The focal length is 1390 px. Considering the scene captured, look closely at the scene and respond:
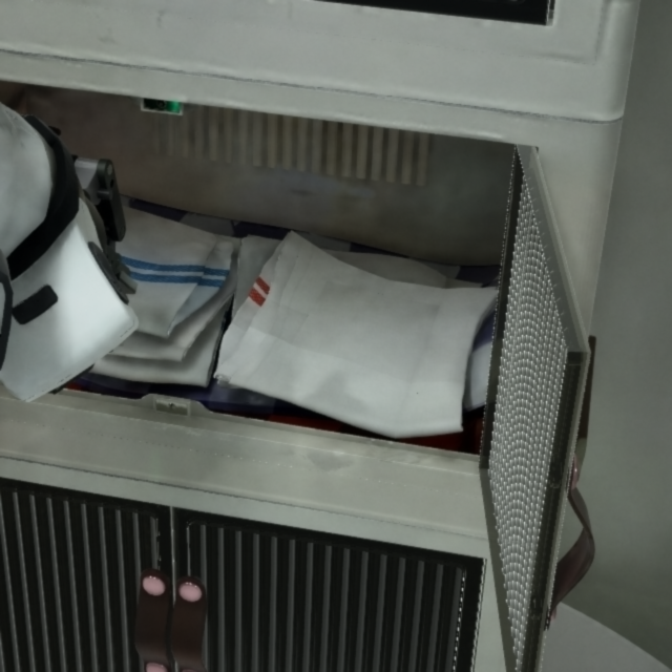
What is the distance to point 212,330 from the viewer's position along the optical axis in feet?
2.955

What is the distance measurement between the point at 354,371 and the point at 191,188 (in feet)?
0.953

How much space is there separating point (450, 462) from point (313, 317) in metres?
0.142

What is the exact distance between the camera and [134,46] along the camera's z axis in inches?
27.57

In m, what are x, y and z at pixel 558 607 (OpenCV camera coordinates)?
(0.185, 0.226, 1.155)

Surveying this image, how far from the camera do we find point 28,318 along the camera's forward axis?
60.4 centimetres

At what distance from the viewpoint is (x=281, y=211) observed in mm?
1059

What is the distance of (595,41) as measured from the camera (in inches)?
25.48

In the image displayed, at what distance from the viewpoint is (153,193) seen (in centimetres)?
107.5

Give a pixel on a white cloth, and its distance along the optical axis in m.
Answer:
(375, 324), 0.875 m

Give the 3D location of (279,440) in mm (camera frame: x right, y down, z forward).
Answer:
(-33, 61, 810)

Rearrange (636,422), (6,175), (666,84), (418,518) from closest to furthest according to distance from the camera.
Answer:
1. (6,175)
2. (418,518)
3. (666,84)
4. (636,422)

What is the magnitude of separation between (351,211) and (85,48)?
0.371 metres

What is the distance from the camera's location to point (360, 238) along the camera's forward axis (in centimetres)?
105.7

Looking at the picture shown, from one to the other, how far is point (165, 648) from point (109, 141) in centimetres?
39.2

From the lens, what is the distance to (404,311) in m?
0.896

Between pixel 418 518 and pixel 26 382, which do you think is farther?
pixel 418 518

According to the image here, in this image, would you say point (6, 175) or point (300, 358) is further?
point (300, 358)
